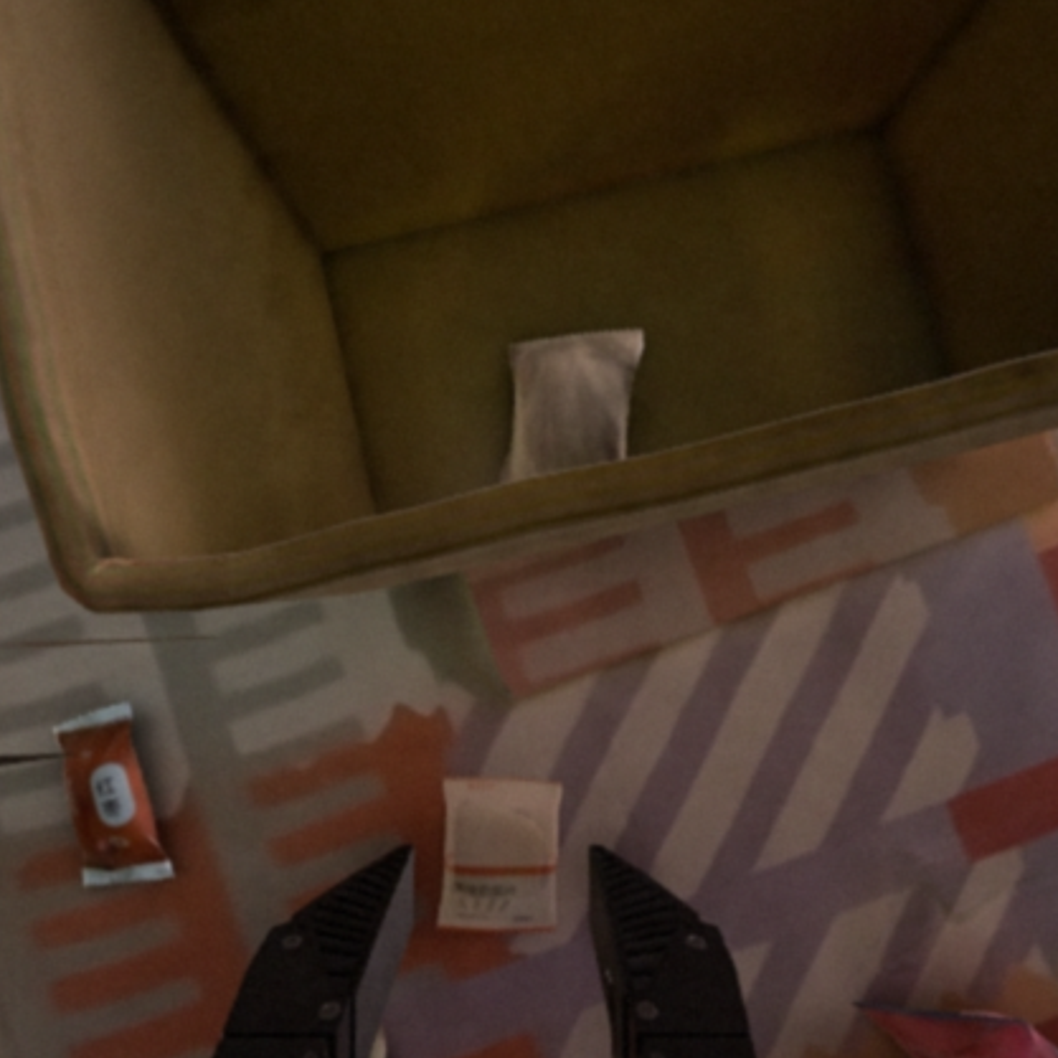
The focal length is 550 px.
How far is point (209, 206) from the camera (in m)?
0.126
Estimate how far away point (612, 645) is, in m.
0.214
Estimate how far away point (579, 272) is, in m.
0.216
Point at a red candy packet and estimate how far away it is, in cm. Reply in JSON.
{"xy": [125, 835], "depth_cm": 19.7}
